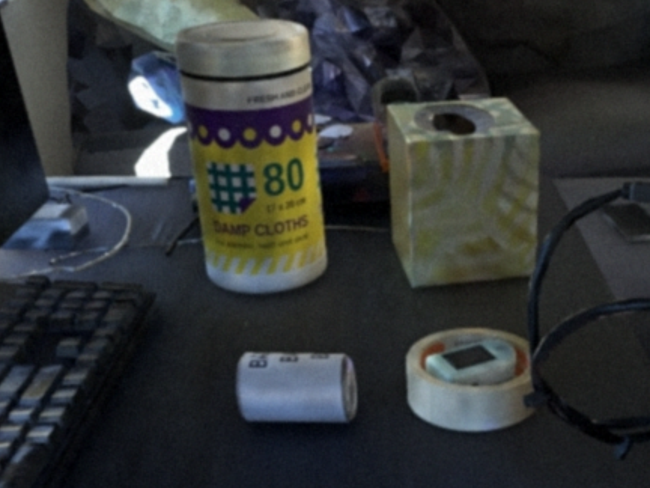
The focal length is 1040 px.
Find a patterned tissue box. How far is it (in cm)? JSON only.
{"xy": [465, 146], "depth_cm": 84.4}
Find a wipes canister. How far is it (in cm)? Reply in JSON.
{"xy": [236, 186], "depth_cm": 84.5}
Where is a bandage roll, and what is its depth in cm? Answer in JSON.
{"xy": [289, 399], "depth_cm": 68.9}
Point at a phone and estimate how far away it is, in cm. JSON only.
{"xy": [632, 219], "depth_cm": 180.3}
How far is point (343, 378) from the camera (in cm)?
68.8
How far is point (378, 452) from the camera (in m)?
0.680
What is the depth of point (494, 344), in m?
0.732
